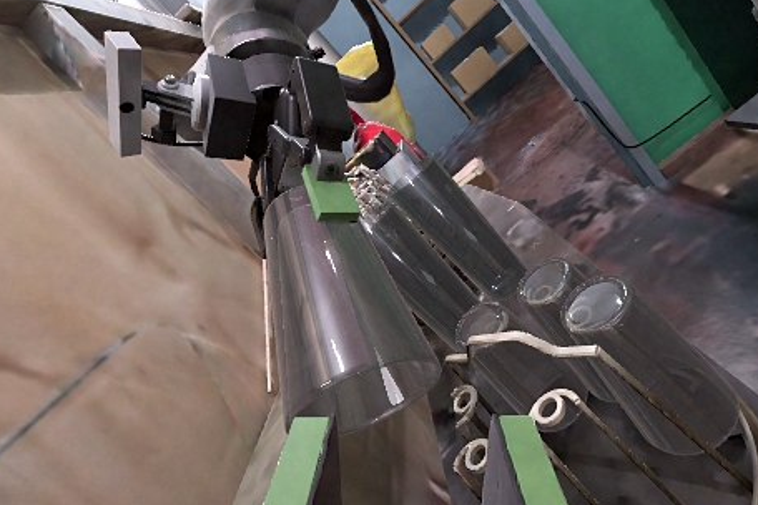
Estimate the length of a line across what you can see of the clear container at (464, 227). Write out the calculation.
True size ≈ 8.1 cm
Edge pixels: (442, 250), (480, 212)
Apparent size = √((480 - 442)² + (250 - 212)²) = 54 px
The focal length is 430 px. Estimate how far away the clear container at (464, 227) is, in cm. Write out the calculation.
Depth = focal length · true size / apparent size = 430 · 8.1 / 54 = 64.5 cm
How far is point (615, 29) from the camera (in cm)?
134.6
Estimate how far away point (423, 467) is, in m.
0.670
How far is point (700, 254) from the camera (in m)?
1.109
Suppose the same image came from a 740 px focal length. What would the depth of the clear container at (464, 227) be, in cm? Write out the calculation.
Depth = focal length · true size / apparent size = 740 · 8.1 / 54 = 111.0 cm
